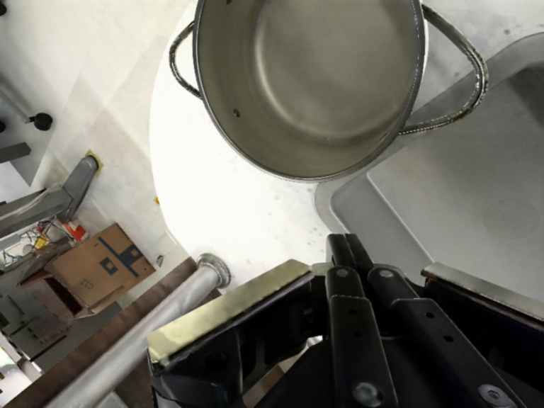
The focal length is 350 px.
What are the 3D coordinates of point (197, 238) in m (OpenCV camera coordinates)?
(-0.081, 0.037, 0.375)

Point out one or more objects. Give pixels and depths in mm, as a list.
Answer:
- big carton (70, 290): 1267 mm
- silver metal pot (353, 103): 232 mm
- red packet (79, 234): 1638 mm

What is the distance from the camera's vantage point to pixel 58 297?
1.530 m

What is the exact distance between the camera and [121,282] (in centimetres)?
139.6

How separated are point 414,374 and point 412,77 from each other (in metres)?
0.177

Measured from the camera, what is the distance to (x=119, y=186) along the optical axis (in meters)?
1.387

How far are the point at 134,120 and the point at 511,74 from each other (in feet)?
3.876

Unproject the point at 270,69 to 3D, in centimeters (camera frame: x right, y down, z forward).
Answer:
(-0.1, -9.7, 25.0)

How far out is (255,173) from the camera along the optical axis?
0.299 m

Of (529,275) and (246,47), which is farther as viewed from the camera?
(529,275)

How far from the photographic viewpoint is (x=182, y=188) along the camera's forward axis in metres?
0.352

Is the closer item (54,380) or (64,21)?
(54,380)

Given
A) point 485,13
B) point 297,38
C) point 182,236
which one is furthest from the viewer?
point 182,236

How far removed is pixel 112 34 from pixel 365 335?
1238mm

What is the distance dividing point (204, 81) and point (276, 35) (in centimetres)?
6.5

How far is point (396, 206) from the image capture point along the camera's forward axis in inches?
12.56

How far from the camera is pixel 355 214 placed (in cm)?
28.8

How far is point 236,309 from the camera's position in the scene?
95 millimetres
